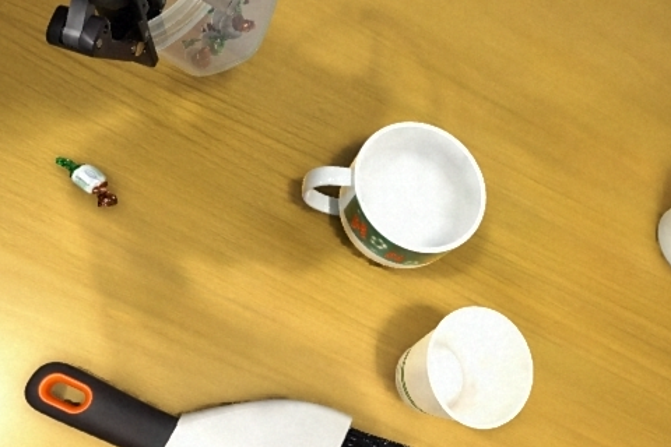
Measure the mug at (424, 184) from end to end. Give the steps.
Actual size ≈ 13.1 cm
Endpoints: (345, 231), (472, 157)
Size in the image = √((472 − 345)² + (231 − 157)²) = 147 px
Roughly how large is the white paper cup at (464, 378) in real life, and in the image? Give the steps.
Actual size ≈ 10.1 cm
Endpoints: (425, 413), (519, 332)
Size in the image = √((519 − 425)² + (413 − 332)²) = 124 px
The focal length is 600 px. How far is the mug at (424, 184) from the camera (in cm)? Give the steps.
Depth = focal length × actual size / size in the image = 600 × 13.1 / 147 = 53.5 cm
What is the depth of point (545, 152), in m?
0.68
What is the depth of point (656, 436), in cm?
60.1
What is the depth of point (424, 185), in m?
0.59
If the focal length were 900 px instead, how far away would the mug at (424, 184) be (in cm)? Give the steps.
Depth = focal length × actual size / size in the image = 900 × 13.1 / 147 = 80.2 cm
